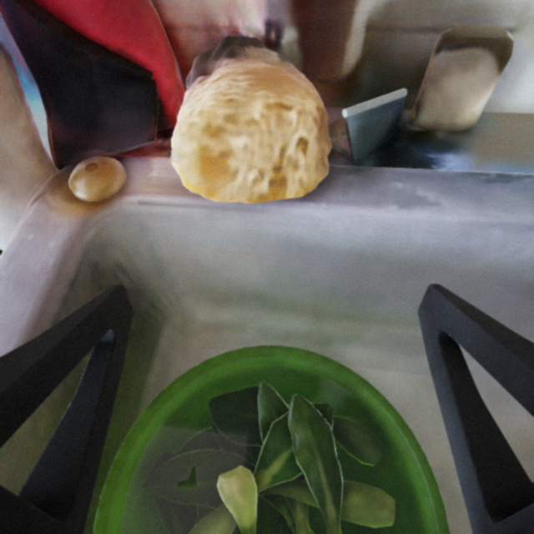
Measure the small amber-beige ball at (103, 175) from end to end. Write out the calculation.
Physical size ≈ 3.3 cm
Endpoints: (69, 187), (124, 169)
Size in pixels = √((124 - 69)² + (187 - 169)²) = 58 px
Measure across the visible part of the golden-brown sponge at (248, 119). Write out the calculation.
Physical size ≈ 7.0 cm
Endpoints: (177, 116), (327, 124)
Size in pixels = √((327 - 177)² + (124 - 116)²) = 150 px
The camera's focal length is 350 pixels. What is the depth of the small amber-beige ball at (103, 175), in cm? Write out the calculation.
Depth = focal length × physical size / size in pixels = 350 × 3.3 / 58 = 19.9 cm
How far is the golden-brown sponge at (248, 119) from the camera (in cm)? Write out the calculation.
Depth = focal length × physical size / size in pixels = 350 × 7.0 / 150 = 16.3 cm
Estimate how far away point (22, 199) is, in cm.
20.9
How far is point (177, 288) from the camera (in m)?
0.281
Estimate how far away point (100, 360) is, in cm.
10.4
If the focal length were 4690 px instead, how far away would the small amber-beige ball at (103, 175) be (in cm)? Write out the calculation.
Depth = focal length × physical size / size in pixels = 4690 × 3.3 / 58 = 266.8 cm
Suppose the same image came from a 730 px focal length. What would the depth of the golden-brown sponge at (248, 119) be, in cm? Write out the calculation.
Depth = focal length × physical size / size in pixels = 730 × 7.0 / 150 = 34.1 cm
